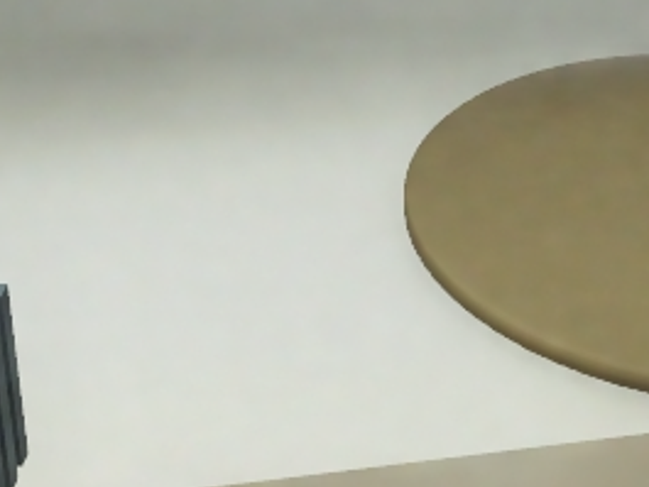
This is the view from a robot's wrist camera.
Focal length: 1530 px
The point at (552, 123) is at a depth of 253mm.
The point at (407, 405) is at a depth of 197mm.
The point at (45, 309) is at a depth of 218mm.
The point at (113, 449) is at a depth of 192mm.
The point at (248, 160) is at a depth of 252mm.
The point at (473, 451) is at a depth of 189mm.
